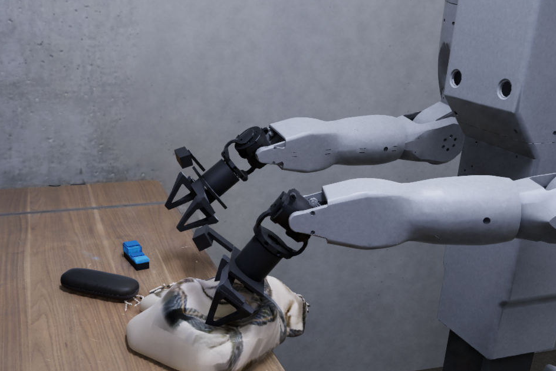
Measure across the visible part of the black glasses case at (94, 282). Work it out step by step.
Actual size: about 15.9 cm
Edge pixels: (61, 276), (138, 291)
Size in the image = sqrt((138 - 61)^2 + (291 - 276)^2) = 78 px
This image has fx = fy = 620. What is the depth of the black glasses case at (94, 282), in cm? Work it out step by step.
Distance from the camera = focal length * actual size / size in the image = 620 * 15.9 / 78 = 126.4 cm
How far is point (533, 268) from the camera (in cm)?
108.0
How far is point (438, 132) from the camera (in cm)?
130.6
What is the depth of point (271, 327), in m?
0.98
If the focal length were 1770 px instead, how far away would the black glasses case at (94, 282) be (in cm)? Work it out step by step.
Distance from the camera = focal length * actual size / size in the image = 1770 * 15.9 / 78 = 360.8 cm
